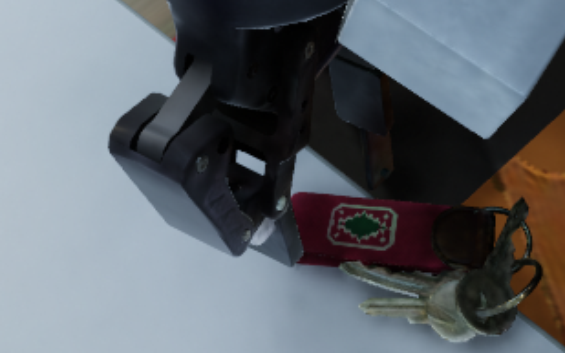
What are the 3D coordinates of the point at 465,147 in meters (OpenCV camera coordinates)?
(0.230, -0.037, 1.324)

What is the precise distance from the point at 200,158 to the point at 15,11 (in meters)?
0.285

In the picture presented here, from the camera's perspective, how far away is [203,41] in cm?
28.1

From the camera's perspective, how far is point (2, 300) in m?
0.431

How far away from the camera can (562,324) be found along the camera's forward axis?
1.170 metres

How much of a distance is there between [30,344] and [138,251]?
0.185ft

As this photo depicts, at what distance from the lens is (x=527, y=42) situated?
0.192 metres

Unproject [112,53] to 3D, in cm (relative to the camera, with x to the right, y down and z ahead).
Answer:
(-8.2, -5.9, 50.2)

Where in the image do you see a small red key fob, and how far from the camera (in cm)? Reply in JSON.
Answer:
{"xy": [485, 310], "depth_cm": 37.9}

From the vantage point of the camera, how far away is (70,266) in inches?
17.16

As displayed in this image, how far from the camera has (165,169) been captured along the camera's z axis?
0.915 feet

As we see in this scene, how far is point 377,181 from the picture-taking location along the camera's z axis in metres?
0.565

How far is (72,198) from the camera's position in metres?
0.456

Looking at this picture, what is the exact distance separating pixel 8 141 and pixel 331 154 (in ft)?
2.926
